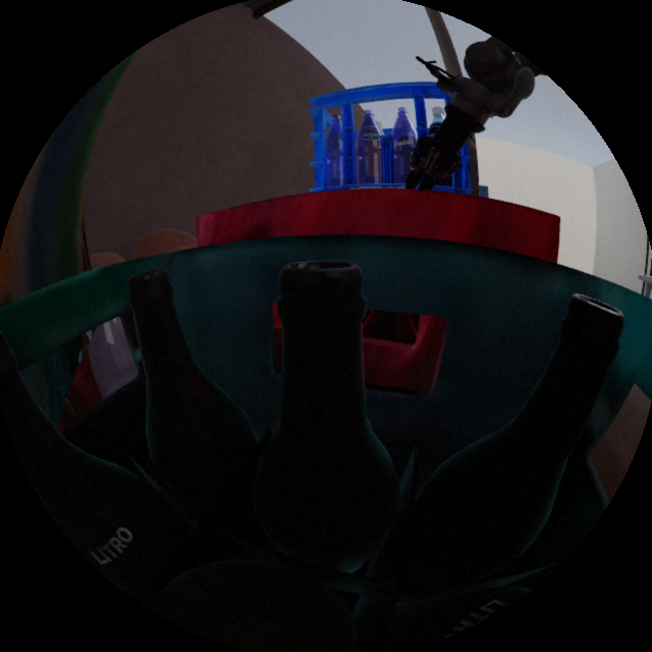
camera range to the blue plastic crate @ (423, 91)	31 cm
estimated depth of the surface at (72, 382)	20 cm
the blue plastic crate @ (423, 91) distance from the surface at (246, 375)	69 cm
